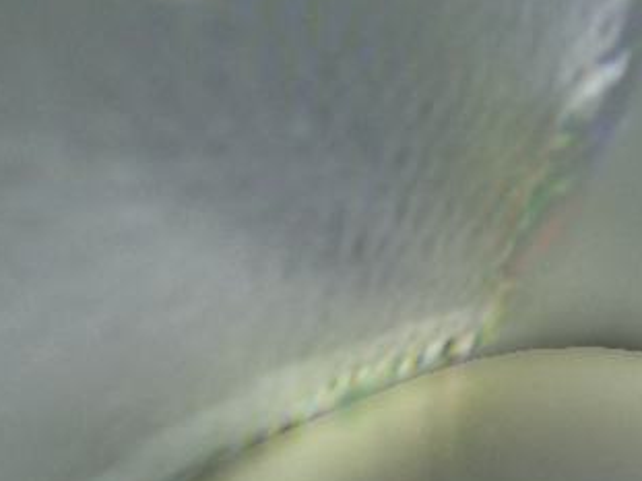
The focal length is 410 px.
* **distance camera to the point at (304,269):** 61 millimeters
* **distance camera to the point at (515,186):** 94 millimeters
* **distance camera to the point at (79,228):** 36 millimeters
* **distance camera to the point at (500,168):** 89 millimeters
